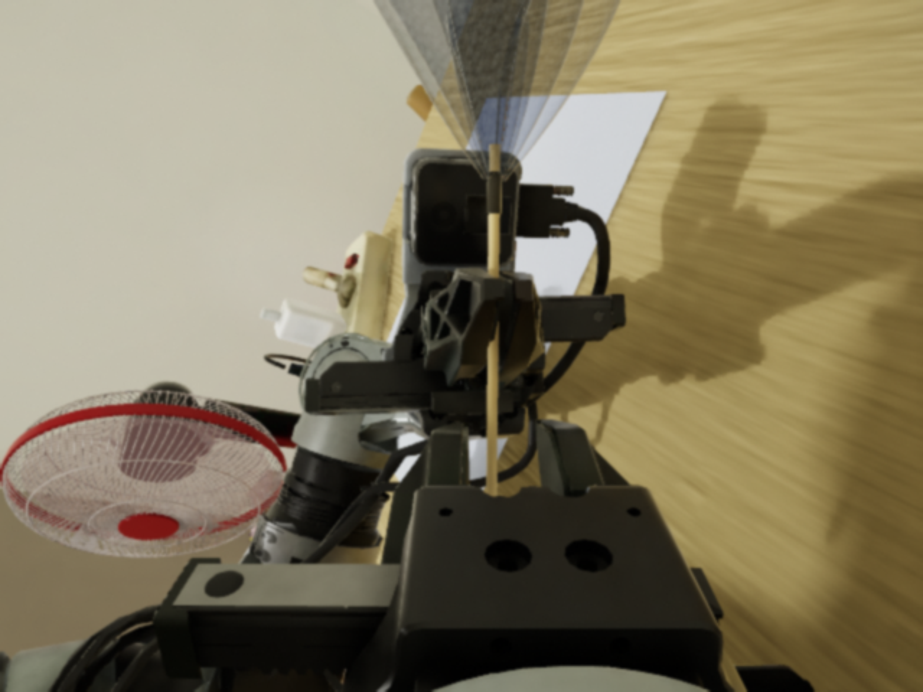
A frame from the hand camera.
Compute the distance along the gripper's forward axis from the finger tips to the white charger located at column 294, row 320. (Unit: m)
Around 0.370 meters to go.
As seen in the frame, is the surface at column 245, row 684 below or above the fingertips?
The surface at column 245, row 684 appears below the fingertips in the frame.
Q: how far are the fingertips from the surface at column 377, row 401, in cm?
6.2 centimeters, roughly.
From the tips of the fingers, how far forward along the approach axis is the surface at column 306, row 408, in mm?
38 millimeters in the pointing direction.
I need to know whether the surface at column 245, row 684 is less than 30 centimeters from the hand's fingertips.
yes
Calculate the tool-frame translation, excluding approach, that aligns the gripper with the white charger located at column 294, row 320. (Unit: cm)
Move the gripper 16.3 centimeters to the left and 9.4 centimeters down.
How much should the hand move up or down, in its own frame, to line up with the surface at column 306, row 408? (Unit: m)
The up/down move of the end effector in its own frame that lines it up with the surface at column 306, row 408 is 0.015 meters down.
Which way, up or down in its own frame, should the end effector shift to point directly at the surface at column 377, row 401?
For pointing at the surface at column 377, row 401, the required vertical shift in the gripper's own frame is down.
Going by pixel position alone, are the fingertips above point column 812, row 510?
Yes.
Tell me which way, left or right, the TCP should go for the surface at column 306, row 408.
For the surface at column 306, row 408, it's left.
